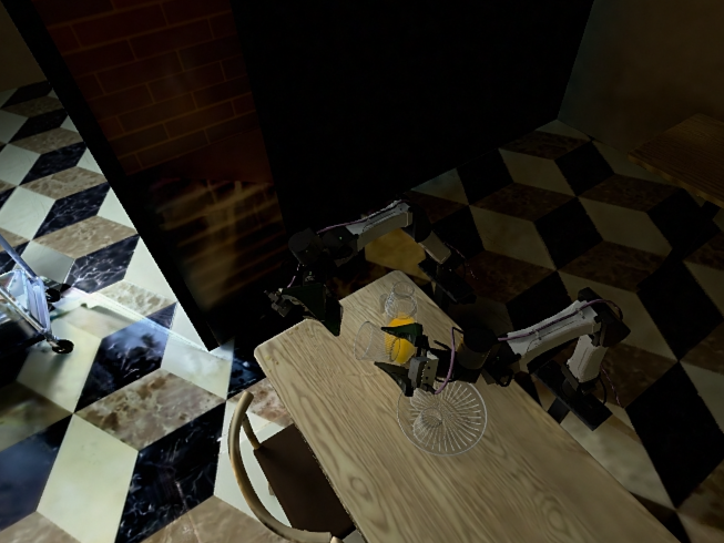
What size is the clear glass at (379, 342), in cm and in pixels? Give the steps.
Actual span ≈ 10.0 cm
Edge pixels: (355, 339), (400, 345)
Span in pixels = sqrt((400 - 355)^2 + (345 - 339)^2) = 45 px
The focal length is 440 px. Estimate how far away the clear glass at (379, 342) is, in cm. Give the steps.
Distance = focal length * actual span / span in pixels = 440 * 10.0 / 45 = 97.8 cm
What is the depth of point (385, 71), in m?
2.327
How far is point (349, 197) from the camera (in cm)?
277.0
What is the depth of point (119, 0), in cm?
117.6
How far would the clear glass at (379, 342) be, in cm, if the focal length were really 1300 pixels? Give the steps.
Distance = focal length * actual span / span in pixels = 1300 * 10.0 / 45 = 288.9 cm
